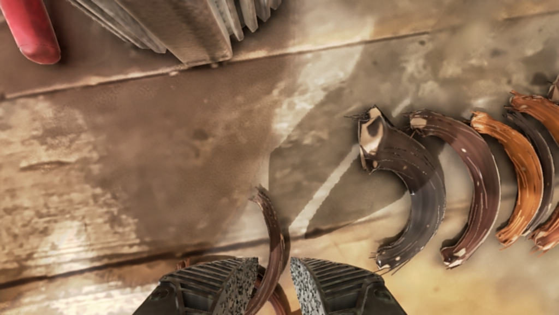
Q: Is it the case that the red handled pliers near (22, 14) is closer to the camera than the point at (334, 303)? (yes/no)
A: No
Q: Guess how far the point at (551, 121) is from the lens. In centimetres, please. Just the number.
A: 12.2
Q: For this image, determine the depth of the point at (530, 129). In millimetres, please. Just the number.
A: 124
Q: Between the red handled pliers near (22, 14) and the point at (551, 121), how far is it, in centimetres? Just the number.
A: 30.8
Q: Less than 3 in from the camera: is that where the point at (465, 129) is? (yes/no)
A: No
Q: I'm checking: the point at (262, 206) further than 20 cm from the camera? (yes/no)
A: No
